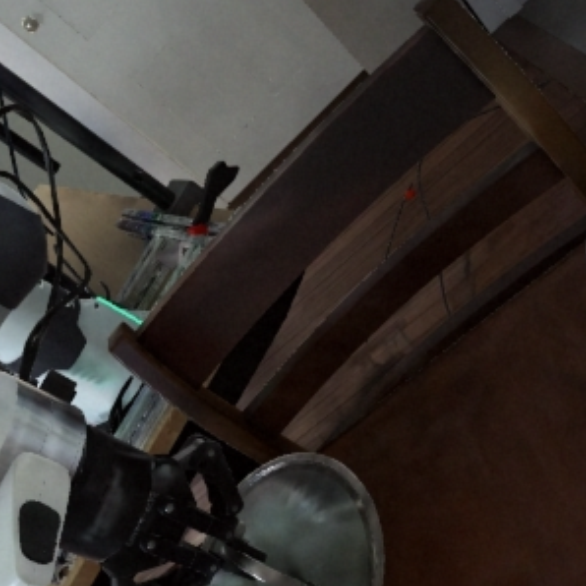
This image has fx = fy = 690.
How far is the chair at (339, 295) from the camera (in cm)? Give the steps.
True size ~ 41.4 cm
Opposite edges: (211, 434), (534, 86)
Apparent size = sqrt((534 - 211)**2 + (434 - 86)**2) = 475 px
Distance = focal length * true size / apparent size = 690 * 41.4 / 475 = 60.1 cm
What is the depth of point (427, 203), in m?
1.93
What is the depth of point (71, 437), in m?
0.39
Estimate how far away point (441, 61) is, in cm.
55.3
